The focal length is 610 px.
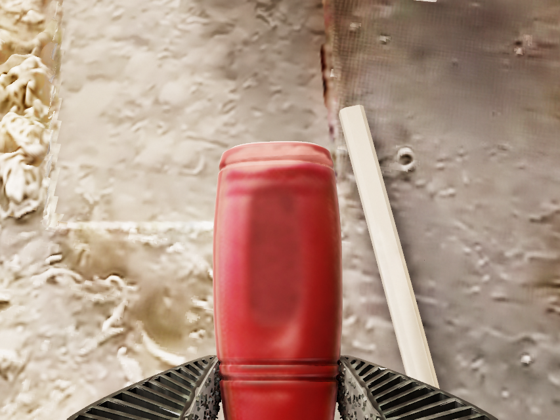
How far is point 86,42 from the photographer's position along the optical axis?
27.6 cm

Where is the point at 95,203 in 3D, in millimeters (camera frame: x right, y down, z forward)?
(-78, -3, 257)

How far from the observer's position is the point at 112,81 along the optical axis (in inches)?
10.70

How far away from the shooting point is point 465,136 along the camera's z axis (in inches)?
10.60

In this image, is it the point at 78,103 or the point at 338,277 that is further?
the point at 78,103

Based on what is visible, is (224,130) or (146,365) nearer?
(146,365)

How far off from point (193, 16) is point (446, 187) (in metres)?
0.138

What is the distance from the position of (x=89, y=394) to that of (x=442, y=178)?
0.557 ft

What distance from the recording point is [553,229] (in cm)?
26.0

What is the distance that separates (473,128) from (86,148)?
0.169 meters

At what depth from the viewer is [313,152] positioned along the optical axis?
173 mm

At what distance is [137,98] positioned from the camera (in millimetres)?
270

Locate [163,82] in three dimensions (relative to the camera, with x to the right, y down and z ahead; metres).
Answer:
(-0.052, -0.057, 0.272)

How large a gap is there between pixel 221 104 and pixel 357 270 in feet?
0.307

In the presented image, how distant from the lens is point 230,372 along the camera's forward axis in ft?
0.526

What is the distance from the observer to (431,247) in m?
0.256

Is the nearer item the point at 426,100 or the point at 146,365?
the point at 146,365

